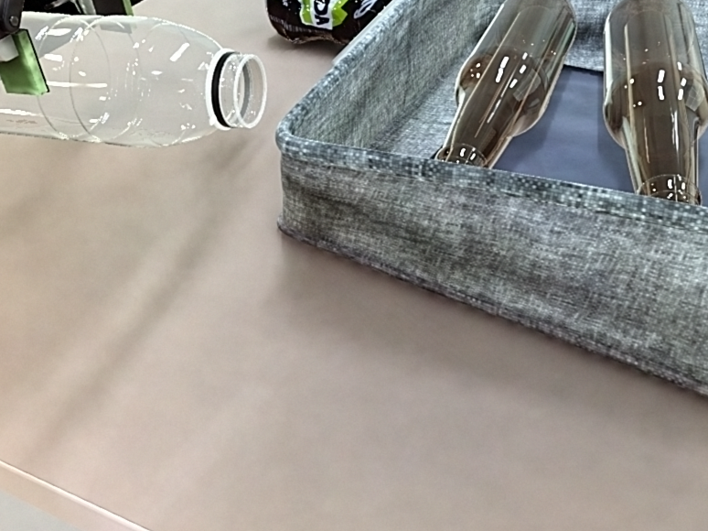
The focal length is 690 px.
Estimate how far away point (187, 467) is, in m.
0.241
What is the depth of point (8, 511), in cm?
118.3
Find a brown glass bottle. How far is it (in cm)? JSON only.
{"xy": [536, 59], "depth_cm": 37.3}
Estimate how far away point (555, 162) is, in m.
0.374
